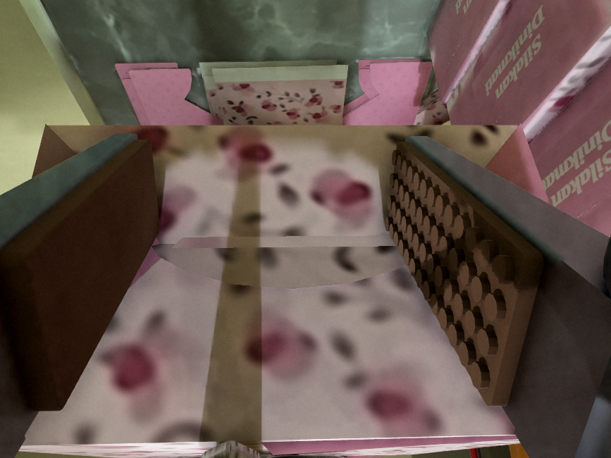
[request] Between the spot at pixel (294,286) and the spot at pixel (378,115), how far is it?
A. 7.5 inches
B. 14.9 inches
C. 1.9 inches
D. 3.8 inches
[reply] B
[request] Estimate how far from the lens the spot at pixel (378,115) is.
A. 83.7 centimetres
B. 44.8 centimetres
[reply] B
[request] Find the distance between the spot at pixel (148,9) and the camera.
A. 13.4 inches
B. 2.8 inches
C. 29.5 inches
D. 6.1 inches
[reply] A
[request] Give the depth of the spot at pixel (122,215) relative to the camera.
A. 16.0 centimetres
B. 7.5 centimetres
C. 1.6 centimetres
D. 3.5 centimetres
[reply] B
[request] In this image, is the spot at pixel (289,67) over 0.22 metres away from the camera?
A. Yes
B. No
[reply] A
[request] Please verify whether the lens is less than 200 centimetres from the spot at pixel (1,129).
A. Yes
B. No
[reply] A
